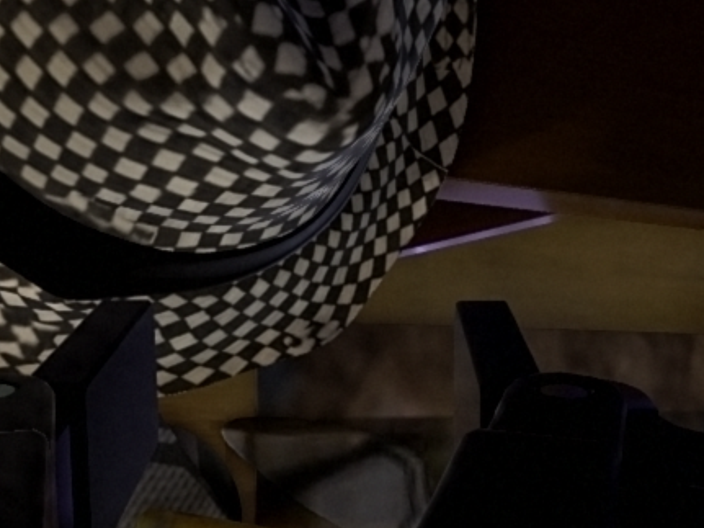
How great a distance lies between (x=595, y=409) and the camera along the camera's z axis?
99mm

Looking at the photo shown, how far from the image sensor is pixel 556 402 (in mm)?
101

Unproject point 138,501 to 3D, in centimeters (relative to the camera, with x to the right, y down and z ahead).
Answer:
(-34.8, 38.4, 176.5)

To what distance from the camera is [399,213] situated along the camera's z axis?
1.141 feet

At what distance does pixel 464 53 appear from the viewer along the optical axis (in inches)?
14.11

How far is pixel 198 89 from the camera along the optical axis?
0.684ft

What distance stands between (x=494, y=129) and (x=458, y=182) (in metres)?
0.024

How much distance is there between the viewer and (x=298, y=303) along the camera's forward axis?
0.321 meters

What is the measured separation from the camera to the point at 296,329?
1.062 feet

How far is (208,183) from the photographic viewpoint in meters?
0.235

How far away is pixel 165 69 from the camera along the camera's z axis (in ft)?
0.696

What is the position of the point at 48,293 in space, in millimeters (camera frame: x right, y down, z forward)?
(-75, 7, 266)

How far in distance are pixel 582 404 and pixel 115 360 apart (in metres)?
0.056

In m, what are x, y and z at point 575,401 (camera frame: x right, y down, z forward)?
(0.021, 0.013, 0.101)

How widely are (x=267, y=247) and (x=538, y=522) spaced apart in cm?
21.8

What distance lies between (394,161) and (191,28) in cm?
14.3
